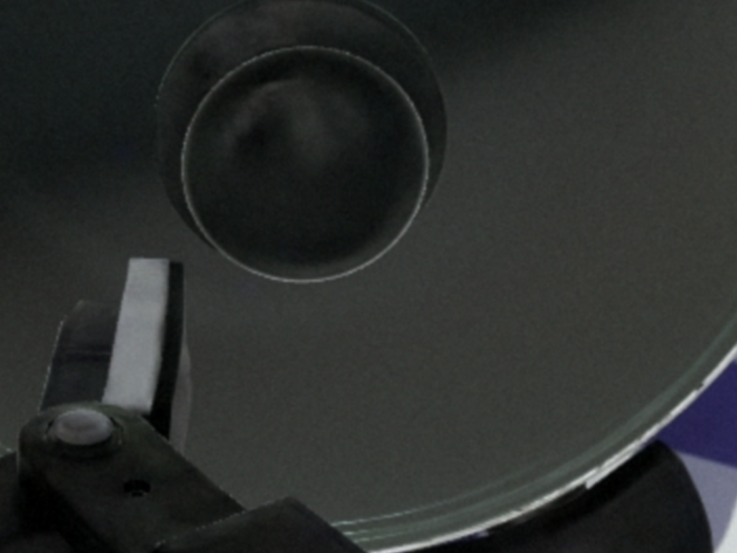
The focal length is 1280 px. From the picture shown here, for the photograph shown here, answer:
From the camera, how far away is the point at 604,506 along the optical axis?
34.6 cm

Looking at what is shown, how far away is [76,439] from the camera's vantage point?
0.357ft

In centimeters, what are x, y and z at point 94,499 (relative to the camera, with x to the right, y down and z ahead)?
(-2.2, 1.8, 10.3)

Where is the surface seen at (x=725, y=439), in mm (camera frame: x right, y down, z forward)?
(125, 58, 467)

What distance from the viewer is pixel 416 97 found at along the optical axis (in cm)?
25.7

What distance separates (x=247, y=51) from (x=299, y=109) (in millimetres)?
23

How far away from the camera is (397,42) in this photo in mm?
253

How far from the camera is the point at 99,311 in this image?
14.4 centimetres

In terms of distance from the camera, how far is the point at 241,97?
23.6 centimetres

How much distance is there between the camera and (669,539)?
350 mm

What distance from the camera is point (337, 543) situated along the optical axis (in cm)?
9.3

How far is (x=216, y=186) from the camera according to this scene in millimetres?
240

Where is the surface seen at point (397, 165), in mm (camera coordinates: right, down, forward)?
(5, -21, 242)
